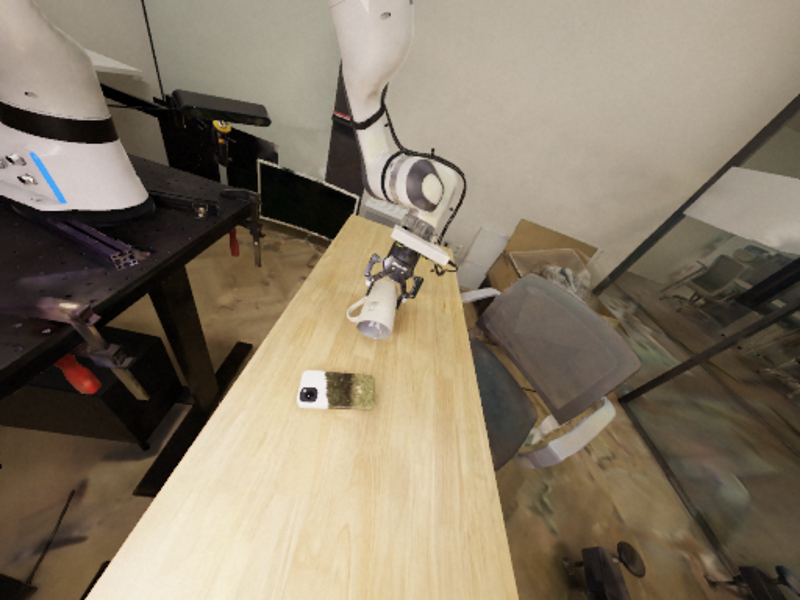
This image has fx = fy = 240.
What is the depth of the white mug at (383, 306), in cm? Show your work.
True span ≈ 13.4 cm
Edge pixels: (359, 331), (398, 292)
Span in pixels = √((398 − 359)² + (331 − 292)²) = 55 px
Distance = focal length × true span ÷ span in pixels = 240 × 13.4 ÷ 55 = 58.5 cm
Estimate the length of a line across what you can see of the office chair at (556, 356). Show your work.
True span ≈ 59.2 cm
Edge pixels: (541, 276), (574, 452)
Span in pixels = √((574 − 541)² + (452 − 276)²) = 179 px
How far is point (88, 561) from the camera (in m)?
0.64
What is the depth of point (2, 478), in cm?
69.4
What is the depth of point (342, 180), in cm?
194.0
